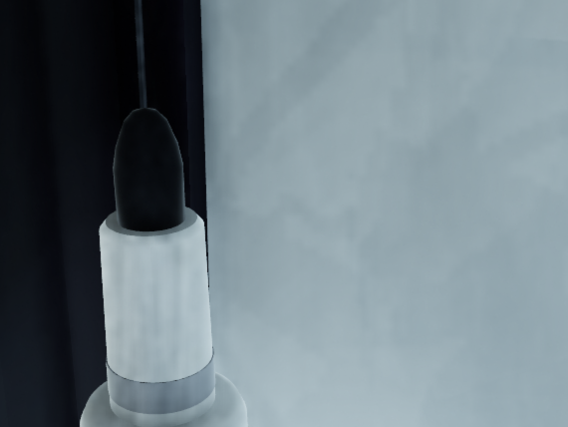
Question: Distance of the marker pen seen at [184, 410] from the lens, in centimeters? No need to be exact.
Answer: 6 centimeters

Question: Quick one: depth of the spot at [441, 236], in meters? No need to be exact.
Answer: 0.09 meters

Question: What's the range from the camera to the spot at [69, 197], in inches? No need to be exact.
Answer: 5 inches

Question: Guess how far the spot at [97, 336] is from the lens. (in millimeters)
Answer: 129 millimeters

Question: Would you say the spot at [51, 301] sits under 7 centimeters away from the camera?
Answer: no

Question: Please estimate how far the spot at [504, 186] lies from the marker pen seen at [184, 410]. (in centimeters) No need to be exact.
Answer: 5 centimeters

